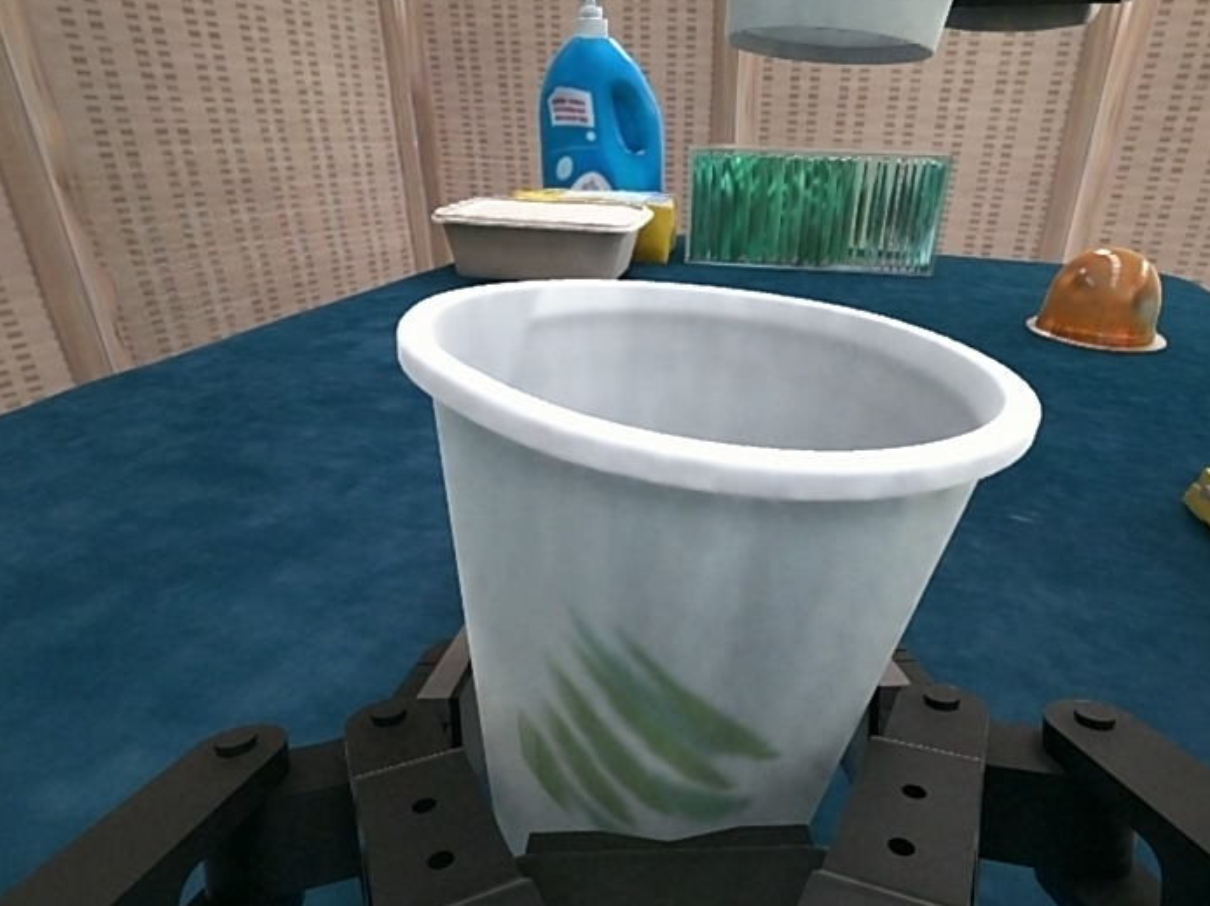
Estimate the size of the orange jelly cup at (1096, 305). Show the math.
True size ≈ 6.8 cm
Edge pixels: (1096, 249), (1096, 346)
Apparent size = 346 − 249 = 97 px
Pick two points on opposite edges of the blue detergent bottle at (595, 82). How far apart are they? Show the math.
True size ≈ 11.1 cm
Edge pixels: (543, 82), (646, 82)
Apparent size = 646 − 543 = 103 px
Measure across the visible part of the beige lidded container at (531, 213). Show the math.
True size ≈ 18.5 cm
Edge pixels: (436, 209), (650, 218)
Apparent size = √((650 − 436)² + (218 − 209)²) = 214 px
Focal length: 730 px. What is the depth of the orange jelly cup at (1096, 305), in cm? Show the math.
Depth = focal length × true size ÷ apparent size = 730 × 6.8 ÷ 97 = 51.2 cm
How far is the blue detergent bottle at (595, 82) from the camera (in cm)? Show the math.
Depth = focal length × true size ÷ apparent size = 730 × 11.1 ÷ 103 = 78.7 cm
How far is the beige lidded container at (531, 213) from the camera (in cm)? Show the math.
Depth = focal length × true size ÷ apparent size = 730 × 18.5 ÷ 214 = 63.1 cm
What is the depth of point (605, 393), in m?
0.125
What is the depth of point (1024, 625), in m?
0.226
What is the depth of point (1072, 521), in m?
0.285
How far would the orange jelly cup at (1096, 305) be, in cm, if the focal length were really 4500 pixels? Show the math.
Depth = focal length × true size ÷ apparent size = 4500 × 6.8 ÷ 97 = 315.5 cm
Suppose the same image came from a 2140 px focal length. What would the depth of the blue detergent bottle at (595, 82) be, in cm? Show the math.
Depth = focal length × true size ÷ apparent size = 2140 × 11.1 ÷ 103 = 230.6 cm
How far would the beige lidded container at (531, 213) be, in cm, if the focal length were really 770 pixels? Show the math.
Depth = focal length × true size ÷ apparent size = 770 × 18.5 ÷ 214 = 66.6 cm
